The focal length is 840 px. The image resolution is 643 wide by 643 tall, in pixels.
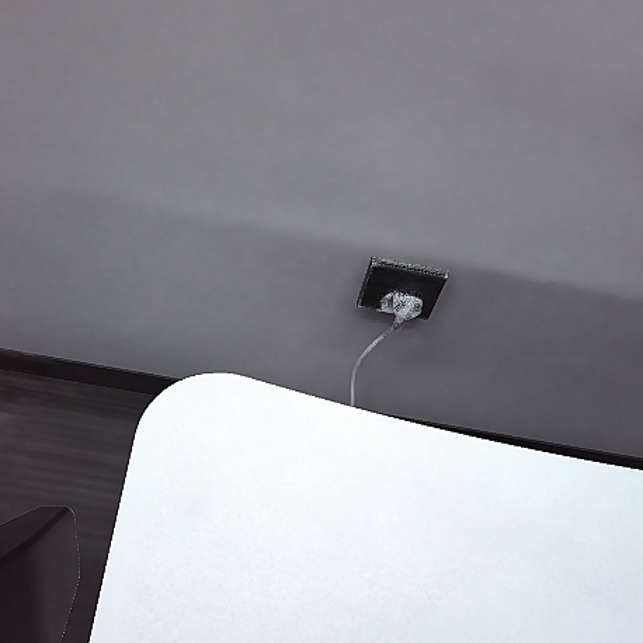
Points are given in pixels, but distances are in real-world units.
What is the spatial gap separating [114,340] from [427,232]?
0.470 metres

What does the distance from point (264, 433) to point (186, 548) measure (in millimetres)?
79

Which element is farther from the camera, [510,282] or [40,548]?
[510,282]

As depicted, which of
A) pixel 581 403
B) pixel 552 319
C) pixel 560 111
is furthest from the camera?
pixel 581 403

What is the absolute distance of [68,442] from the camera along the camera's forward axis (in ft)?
3.799

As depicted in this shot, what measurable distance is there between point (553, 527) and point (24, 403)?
2.925ft

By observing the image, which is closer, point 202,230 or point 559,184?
point 559,184

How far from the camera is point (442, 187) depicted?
806 mm

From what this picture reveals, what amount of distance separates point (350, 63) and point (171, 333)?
0.493 m

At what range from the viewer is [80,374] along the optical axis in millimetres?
1189

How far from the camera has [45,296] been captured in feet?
3.419

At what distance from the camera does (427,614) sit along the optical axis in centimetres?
43.9

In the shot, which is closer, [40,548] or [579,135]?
[40,548]

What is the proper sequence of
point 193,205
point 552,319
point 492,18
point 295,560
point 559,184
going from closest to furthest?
point 295,560 → point 492,18 → point 559,184 → point 193,205 → point 552,319

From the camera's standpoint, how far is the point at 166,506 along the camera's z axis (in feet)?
1.478

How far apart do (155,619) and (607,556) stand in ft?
0.827

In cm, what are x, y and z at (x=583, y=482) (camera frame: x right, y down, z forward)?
(15.6, 9.6, 49.6)

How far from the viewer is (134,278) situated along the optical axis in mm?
989

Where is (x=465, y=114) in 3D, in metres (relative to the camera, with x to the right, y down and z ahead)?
(0.125, -0.179, 0.729)

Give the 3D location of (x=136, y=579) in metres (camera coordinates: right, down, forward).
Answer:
(-0.094, 0.131, 0.427)

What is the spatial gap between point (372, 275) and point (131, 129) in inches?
11.64

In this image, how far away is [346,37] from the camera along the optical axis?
26.70 inches

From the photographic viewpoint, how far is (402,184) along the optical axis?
2.654ft
